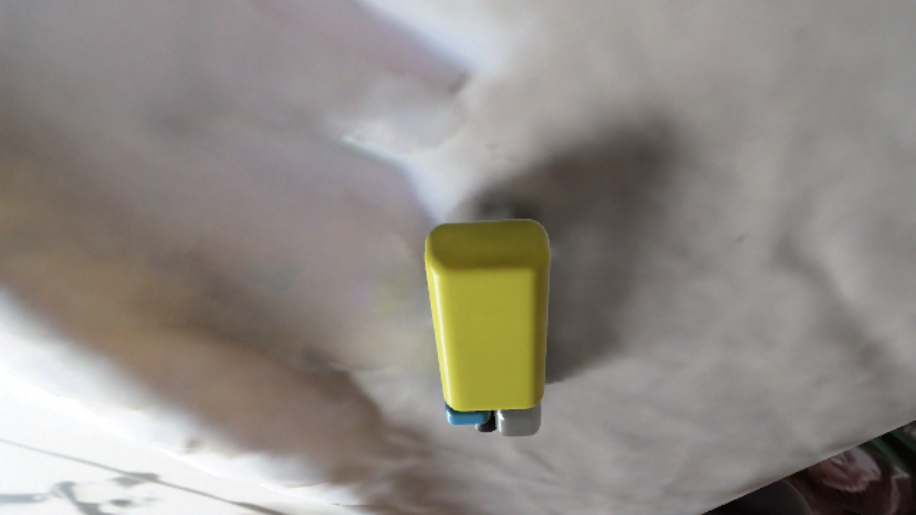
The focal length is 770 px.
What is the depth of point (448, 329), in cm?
13.8
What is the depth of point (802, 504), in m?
0.561
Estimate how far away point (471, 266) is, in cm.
12.5
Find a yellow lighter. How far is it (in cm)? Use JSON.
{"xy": [508, 314], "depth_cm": 13.4}
